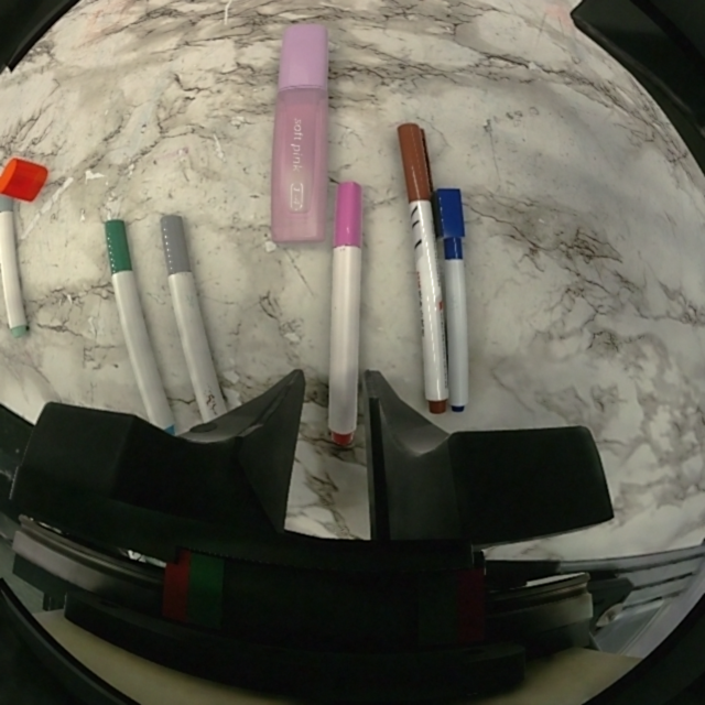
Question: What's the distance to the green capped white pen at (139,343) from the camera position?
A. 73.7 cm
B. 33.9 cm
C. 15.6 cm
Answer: C. 15.6 cm

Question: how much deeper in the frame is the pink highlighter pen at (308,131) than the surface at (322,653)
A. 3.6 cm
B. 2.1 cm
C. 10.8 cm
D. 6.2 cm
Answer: C. 10.8 cm

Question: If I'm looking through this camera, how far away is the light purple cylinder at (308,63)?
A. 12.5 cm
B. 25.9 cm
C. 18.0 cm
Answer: A. 12.5 cm

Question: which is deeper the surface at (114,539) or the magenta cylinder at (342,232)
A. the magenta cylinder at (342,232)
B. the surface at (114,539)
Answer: A. the magenta cylinder at (342,232)

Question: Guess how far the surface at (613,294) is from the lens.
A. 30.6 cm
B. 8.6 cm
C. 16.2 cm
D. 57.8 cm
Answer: C. 16.2 cm

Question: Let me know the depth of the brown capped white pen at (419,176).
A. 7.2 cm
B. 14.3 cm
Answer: B. 14.3 cm

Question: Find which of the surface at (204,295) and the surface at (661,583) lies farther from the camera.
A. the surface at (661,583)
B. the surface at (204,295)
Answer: A. the surface at (661,583)

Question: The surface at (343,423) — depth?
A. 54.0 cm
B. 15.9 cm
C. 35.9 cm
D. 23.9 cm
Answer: B. 15.9 cm

